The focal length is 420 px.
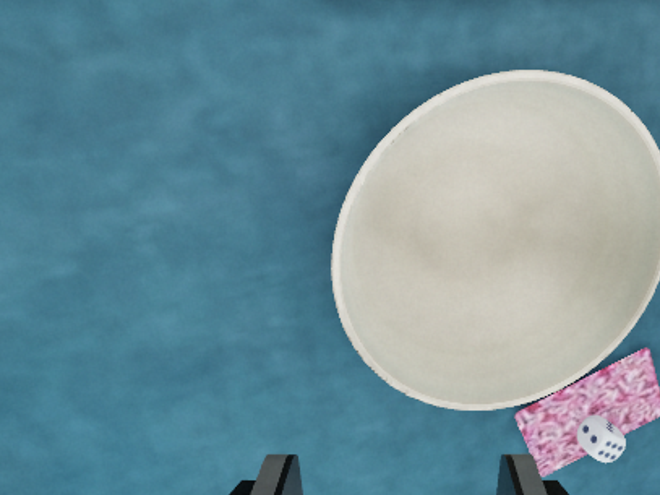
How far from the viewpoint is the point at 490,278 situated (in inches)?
7.11

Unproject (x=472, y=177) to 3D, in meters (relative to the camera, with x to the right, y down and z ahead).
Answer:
(0.061, -0.030, 0.168)

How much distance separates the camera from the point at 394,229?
0.565 feet

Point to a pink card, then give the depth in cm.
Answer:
(628, 408), 21.6 cm

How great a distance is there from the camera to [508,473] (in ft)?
0.29

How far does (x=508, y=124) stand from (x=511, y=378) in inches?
3.87

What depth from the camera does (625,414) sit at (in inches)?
8.56

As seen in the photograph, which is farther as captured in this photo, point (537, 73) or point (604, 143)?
point (604, 143)

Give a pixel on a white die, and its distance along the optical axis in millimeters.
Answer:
(600, 445), 201 millimeters

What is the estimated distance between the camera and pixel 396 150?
0.475 feet

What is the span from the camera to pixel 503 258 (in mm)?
179

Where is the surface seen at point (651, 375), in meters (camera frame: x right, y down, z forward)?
(0.183, 0.073, 0.209)

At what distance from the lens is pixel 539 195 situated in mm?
166

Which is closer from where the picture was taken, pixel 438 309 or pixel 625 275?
pixel 625 275

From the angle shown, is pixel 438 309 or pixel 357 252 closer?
pixel 357 252

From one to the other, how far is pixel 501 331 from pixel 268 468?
11.4 cm

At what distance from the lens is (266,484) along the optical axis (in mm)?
95

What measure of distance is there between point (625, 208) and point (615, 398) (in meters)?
0.14

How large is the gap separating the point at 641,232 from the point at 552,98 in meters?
0.06
